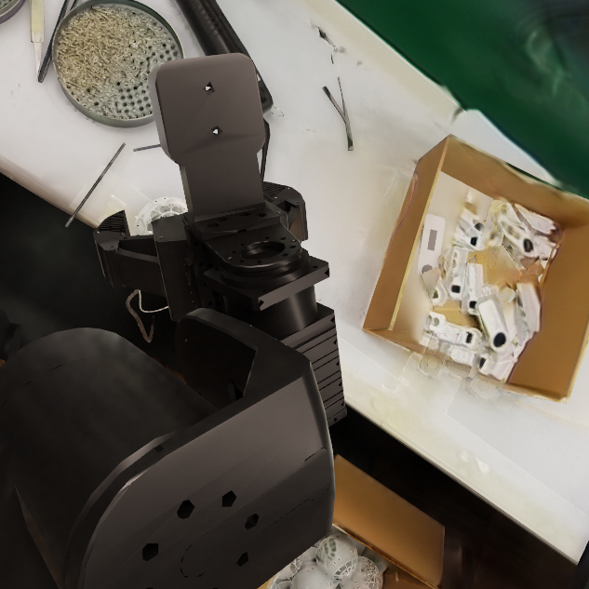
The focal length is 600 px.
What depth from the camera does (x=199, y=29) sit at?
558 mm

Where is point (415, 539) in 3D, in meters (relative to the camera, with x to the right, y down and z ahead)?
(0.170, 0.345, 0.849)

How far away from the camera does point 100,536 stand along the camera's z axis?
0.166 m

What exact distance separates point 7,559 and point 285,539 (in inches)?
3.77

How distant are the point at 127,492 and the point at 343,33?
575 millimetres

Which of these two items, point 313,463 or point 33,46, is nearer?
point 313,463

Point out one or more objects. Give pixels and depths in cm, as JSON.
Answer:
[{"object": "grey tray", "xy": [147, 11], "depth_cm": 56.1}]

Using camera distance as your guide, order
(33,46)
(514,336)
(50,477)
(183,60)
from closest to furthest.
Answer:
(50,477) < (183,60) < (33,46) < (514,336)

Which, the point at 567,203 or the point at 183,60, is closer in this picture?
the point at 183,60

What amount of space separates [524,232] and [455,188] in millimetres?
87

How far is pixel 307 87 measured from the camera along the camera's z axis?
0.614 meters

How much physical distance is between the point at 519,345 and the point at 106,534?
55.9cm

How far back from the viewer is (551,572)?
3.129 feet

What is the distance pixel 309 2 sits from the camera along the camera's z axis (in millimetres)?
623

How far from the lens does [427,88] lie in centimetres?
65.2

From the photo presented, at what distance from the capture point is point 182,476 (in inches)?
7.05

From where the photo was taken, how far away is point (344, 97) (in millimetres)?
624

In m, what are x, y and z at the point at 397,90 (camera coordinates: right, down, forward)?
(0.110, -0.217, 0.642)
